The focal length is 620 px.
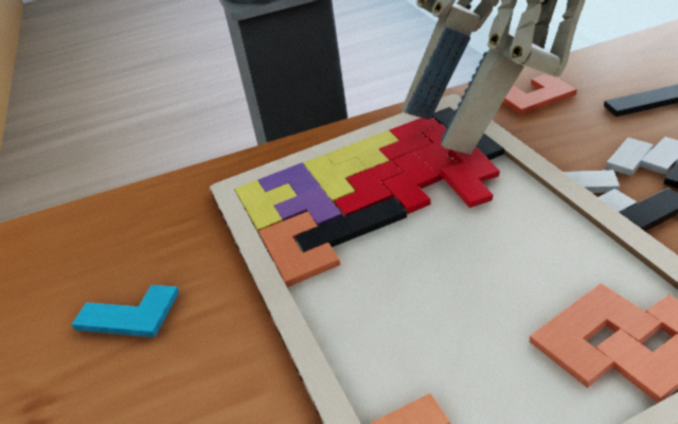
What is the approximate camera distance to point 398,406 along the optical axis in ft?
0.814

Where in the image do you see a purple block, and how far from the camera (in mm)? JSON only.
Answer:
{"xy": [320, 199], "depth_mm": 351}

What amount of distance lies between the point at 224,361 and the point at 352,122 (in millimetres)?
207

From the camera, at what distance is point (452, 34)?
35.6 centimetres

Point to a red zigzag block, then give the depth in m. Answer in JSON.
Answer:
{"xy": [398, 148], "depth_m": 0.378}

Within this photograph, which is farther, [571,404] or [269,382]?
[269,382]

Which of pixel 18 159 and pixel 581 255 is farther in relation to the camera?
pixel 18 159

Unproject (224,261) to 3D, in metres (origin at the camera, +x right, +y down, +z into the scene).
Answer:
(-0.062, 0.027, 0.335)

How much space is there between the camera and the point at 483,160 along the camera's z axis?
35.2cm

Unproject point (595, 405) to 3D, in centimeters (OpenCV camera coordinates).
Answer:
(9.8, 7.4, 23.5)

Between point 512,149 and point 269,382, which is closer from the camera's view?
point 269,382

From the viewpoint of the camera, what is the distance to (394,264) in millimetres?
309

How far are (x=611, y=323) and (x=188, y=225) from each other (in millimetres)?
232

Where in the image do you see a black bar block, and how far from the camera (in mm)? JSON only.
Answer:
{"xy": [646, 100], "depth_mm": 395}

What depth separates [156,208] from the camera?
0.381 m

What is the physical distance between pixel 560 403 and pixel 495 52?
175 mm

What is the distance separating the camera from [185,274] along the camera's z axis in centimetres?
33.1

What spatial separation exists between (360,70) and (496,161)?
179.7 cm

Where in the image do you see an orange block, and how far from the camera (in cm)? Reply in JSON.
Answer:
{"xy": [637, 366], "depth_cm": 24.0}

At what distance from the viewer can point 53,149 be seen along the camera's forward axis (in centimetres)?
194.6

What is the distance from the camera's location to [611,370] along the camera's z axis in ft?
0.806
